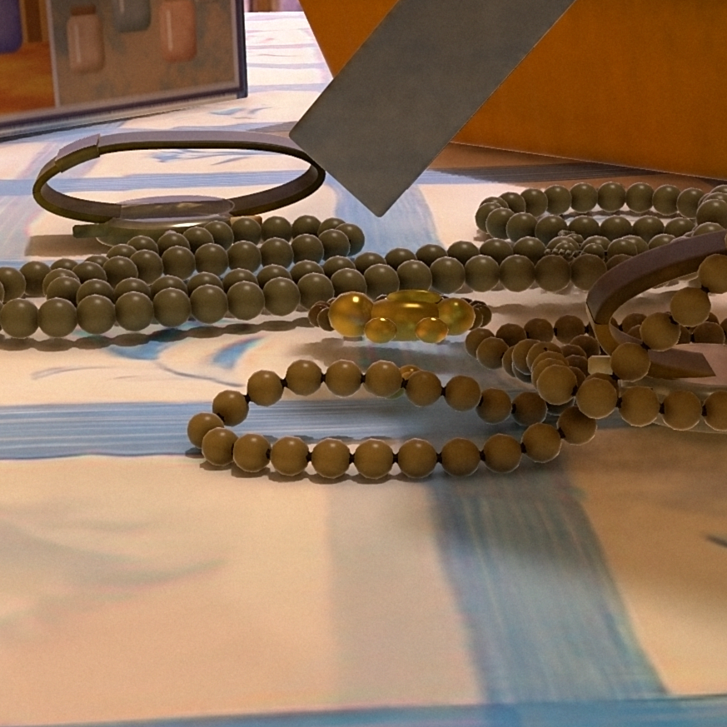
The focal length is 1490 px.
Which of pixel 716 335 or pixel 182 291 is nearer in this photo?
pixel 716 335

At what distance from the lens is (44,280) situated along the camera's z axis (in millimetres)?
343

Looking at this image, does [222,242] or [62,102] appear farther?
[62,102]

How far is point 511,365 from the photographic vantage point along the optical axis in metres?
0.282

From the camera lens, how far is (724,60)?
44.4 centimetres

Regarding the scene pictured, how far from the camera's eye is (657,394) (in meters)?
0.253

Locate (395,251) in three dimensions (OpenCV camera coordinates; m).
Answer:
(0.008, -0.026, 0.354)

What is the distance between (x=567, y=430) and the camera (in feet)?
0.785

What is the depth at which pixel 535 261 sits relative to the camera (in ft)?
1.182

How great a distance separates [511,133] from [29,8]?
0.671 feet

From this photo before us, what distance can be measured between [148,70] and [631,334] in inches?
15.53

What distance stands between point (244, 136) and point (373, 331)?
12.4 centimetres

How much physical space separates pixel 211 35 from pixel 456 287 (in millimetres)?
356

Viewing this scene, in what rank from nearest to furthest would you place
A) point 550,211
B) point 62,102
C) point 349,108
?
point 349,108 < point 550,211 < point 62,102

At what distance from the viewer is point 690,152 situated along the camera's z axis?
470mm

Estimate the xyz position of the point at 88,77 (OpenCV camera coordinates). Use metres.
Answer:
(-0.114, -0.118, 0.617)

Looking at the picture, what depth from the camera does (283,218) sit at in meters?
0.394
